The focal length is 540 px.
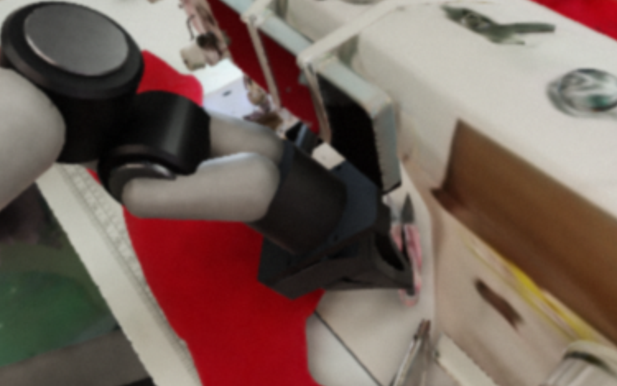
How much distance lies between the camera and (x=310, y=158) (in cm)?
32.2

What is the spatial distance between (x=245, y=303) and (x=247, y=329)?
1.9 cm

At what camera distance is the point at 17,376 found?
1.021m

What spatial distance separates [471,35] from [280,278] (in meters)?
0.186

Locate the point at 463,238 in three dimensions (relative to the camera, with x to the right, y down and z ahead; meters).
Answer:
(0.074, 0.022, 0.257)

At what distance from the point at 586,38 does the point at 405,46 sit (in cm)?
7.6

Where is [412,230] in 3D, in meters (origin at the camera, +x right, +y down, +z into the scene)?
(0.081, 0.030, 0.423)

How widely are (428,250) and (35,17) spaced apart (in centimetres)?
30.6

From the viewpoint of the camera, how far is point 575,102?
0.205 metres

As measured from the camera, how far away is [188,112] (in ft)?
0.995

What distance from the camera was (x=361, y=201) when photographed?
0.316 metres

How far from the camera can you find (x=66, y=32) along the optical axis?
10.05 inches

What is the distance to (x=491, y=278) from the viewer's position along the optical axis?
25.6cm

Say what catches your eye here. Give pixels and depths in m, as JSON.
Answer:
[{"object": "pink thread snips", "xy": [415, 252], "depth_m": 0.410}]

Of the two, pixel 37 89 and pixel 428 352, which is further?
pixel 428 352

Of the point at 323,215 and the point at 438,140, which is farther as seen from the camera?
the point at 323,215

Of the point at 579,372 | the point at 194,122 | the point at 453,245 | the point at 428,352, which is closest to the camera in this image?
the point at 579,372

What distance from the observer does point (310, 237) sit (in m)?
0.319
